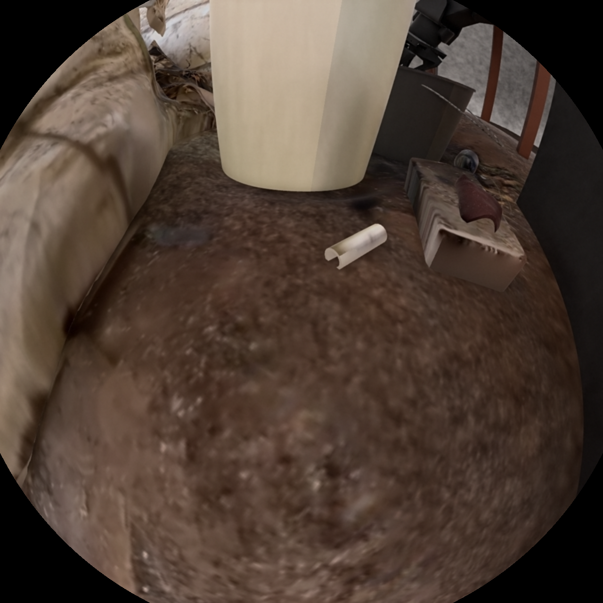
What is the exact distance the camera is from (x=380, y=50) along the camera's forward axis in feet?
0.389

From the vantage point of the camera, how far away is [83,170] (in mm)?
104

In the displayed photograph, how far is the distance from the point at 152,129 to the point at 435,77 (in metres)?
0.396

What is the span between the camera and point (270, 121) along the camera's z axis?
180mm

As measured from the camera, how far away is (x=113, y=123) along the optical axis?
0.117m

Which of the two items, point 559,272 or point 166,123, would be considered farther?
point 166,123

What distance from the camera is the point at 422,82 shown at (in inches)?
7.96

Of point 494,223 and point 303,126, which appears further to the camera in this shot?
point 303,126

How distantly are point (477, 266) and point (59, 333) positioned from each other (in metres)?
0.329

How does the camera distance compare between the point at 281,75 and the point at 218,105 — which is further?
the point at 218,105

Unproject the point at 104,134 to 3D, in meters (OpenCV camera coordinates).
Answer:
(-0.171, -0.144, 0.111)

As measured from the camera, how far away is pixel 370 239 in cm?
16.4

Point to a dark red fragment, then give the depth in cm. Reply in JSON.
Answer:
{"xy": [472, 195], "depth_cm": 14.7}

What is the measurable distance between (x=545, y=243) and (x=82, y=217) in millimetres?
409

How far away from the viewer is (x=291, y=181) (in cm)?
23.9

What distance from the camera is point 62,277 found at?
0.107 meters

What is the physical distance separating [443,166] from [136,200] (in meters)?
0.363

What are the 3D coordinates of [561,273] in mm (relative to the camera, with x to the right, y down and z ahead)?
(218, -23, 105)
